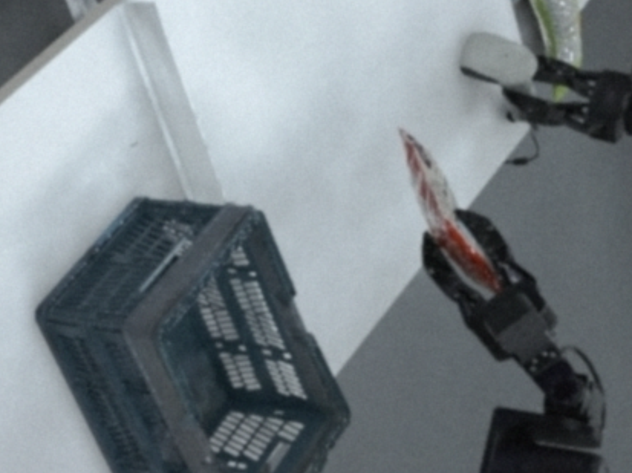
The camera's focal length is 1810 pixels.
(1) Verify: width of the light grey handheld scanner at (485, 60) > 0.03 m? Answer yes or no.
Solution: yes
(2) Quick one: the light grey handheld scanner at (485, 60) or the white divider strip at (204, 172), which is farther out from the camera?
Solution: light grey handheld scanner
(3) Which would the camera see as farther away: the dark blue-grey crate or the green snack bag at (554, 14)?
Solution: green snack bag
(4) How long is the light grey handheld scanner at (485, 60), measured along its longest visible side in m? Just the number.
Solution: 0.10
